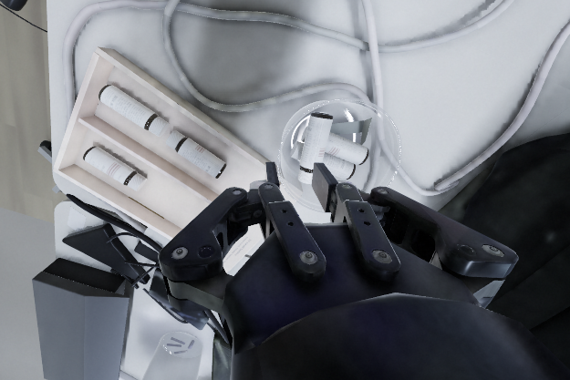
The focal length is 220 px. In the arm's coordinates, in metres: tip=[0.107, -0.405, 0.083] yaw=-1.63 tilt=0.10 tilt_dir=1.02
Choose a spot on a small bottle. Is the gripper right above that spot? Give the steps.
Small bottle: pixel (313, 153)
Going straight down, the gripper lands at: (286, 138)
Error right in the image ≈ 0.026 m
Error up in the image ≈ -0.004 m
Image right, in the arm's axes = (cos(yaw), sin(yaw)) = (cos(-1.63), sin(-1.63)) = (-0.059, -0.998)
Image up, in the arm's axes = (-sin(yaw), cos(yaw)) = (0.998, -0.059)
Move = error right * image right + error up * image up = 0.026 * (-0.059, -0.998) + (-0.004) * (0.998, -0.059) = (-0.006, -0.026) m
Target = tip + move = (0.107, -0.405) + (-0.006, -0.026) = (0.101, -0.431) m
Length of the move = sqrt((-0.006)^2 + (-0.026)^2) = 0.027 m
Lined up (within 0.02 m)? 0.027 >= 0.02, so no
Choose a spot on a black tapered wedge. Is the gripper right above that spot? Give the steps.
Black tapered wedge: pixel (94, 241)
Going straight down, the gripper lands at: (286, 138)
Error right in the image ≈ -0.295 m
Error up in the image ≈ -0.169 m
Image right, in the arm's axes = (cos(yaw), sin(yaw)) = (cos(-1.63), sin(-1.63)) = (-0.059, -0.998)
Image up, in the arm's axes = (-sin(yaw), cos(yaw)) = (0.998, -0.059)
Move = error right * image right + error up * image up = -0.295 * (-0.059, -0.998) + (-0.169) * (0.998, -0.059) = (-0.151, 0.304) m
Target = tip + move = (0.107, -0.405) + (-0.151, 0.304) = (-0.044, -0.101) m
Length of the move = sqrt((-0.151)^2 + 0.304^2) = 0.339 m
Lined up (within 0.02 m)? 0.339 >= 0.02, so no
